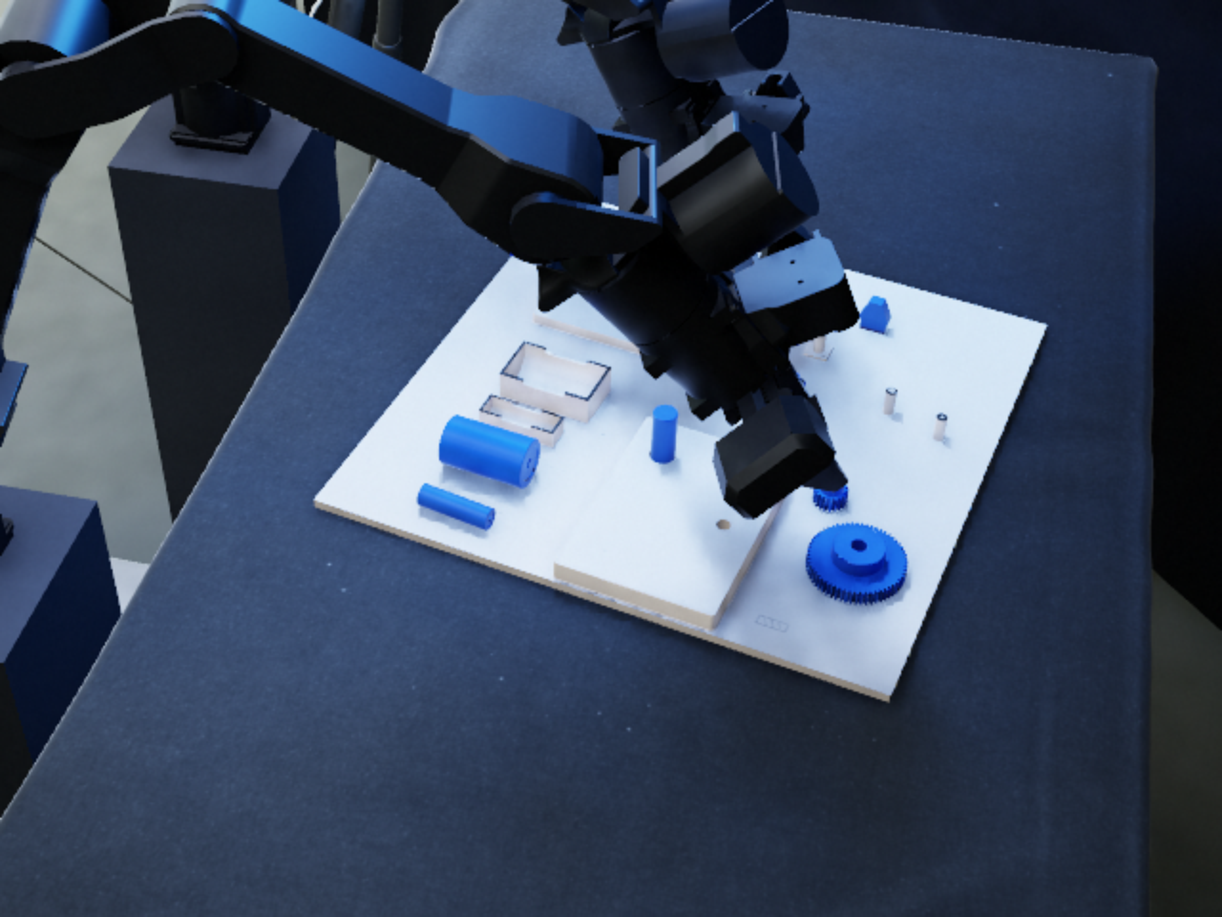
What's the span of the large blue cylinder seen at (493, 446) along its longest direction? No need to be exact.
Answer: 6 cm
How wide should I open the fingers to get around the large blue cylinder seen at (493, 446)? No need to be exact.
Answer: 3 cm
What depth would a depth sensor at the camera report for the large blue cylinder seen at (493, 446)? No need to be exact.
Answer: 117 cm
